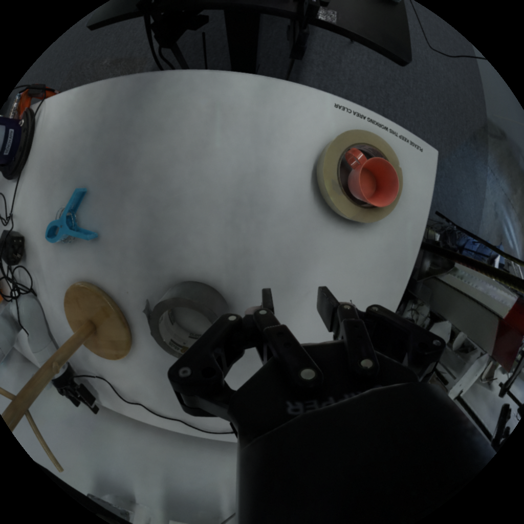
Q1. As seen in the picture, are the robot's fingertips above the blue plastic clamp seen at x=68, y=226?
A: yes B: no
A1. B

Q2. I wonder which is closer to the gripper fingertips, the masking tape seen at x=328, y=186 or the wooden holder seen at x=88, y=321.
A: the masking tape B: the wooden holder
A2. A

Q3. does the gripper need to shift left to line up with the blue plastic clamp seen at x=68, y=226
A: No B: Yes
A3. B

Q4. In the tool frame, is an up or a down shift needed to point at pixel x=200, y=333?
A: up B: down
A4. B

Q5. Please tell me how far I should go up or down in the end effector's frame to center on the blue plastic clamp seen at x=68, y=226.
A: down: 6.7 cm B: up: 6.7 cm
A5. B

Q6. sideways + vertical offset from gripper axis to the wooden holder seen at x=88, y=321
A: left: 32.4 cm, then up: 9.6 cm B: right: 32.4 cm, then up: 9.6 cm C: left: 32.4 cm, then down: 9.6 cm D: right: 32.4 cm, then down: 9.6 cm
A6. C

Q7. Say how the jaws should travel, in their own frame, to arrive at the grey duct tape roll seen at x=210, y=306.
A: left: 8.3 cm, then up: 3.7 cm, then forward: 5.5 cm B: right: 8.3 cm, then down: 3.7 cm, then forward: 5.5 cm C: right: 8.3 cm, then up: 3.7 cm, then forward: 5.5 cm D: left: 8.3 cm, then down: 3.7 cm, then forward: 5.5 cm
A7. D

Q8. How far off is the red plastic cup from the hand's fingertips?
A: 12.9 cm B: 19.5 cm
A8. B

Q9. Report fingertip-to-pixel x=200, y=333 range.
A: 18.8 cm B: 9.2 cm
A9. A

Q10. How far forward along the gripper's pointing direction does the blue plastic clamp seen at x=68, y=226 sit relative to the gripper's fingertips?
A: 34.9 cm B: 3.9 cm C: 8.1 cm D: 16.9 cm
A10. C

